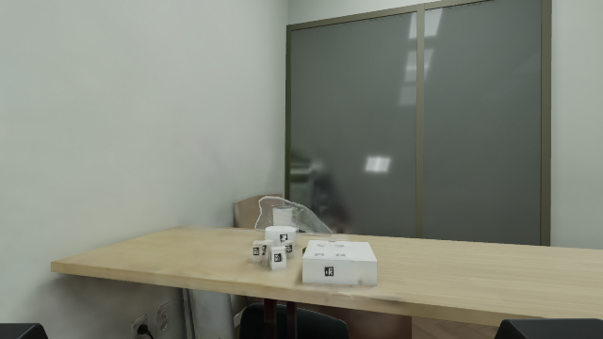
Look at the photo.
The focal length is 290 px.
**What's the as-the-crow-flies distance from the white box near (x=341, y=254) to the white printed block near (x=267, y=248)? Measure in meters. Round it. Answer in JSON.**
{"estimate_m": 0.20}

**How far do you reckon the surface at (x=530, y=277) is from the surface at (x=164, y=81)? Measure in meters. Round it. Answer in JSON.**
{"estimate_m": 1.37}

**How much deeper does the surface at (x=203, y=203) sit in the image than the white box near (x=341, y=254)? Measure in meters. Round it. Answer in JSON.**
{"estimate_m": 0.75}

